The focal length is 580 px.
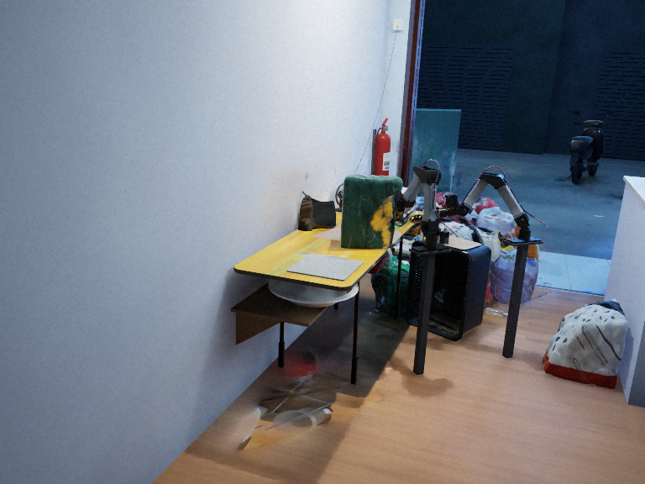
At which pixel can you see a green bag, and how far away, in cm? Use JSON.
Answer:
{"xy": [380, 282], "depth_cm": 393.4}

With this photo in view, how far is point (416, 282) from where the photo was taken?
12.599 ft

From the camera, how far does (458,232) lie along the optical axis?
158.51 inches

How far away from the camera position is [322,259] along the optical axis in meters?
2.749

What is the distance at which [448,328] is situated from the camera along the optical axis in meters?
3.756

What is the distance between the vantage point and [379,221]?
2928mm

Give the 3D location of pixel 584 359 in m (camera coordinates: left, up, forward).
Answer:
(-1.420, -0.636, 3.130)

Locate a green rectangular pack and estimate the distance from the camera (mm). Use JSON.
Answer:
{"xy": [361, 197], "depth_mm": 2877}

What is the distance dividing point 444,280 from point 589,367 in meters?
1.108

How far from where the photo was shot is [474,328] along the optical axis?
373.6 centimetres

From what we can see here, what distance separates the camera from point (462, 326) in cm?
358.0

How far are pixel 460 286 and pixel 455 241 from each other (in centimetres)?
35.1

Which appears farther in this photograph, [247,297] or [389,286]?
[389,286]

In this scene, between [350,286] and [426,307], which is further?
[426,307]

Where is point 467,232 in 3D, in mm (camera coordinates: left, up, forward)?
(-1013, 68, 4030)

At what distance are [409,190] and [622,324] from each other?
132.2 centimetres

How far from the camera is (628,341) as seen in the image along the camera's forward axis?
315.7cm

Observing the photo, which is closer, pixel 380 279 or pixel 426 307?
pixel 426 307

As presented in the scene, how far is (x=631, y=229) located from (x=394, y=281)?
1.486 meters

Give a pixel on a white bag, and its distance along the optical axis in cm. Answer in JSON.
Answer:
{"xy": [598, 358], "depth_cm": 311.0}
